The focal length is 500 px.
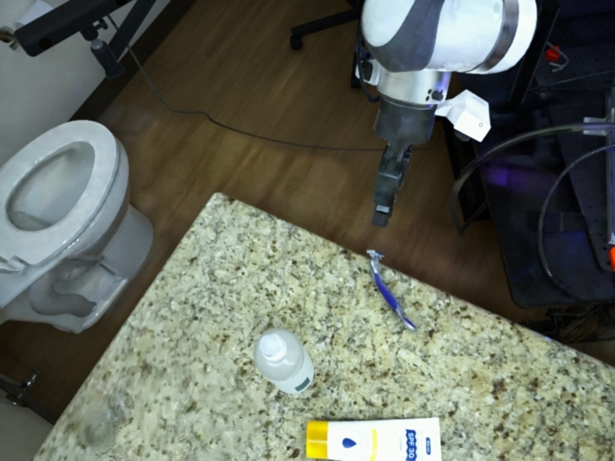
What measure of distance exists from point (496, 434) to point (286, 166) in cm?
132.4

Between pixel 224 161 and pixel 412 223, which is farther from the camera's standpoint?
pixel 224 161

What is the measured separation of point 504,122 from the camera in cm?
93.5

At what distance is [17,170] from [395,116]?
121.1 centimetres

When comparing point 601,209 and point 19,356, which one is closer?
point 601,209

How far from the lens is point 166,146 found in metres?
1.910

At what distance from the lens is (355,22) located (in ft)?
6.787

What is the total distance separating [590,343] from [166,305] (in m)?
1.238

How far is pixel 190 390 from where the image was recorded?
67.6 cm

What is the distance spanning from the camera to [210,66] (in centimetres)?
206.1

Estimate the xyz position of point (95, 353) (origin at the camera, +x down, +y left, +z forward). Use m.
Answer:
(0.387, 0.667, 1.588)

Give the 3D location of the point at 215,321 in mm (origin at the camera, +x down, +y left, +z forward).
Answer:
(128, 131, 713)

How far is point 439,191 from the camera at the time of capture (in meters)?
1.689

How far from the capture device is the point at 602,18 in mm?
1015

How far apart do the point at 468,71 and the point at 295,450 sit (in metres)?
0.487

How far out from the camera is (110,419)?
0.672 meters

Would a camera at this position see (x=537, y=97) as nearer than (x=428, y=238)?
Yes
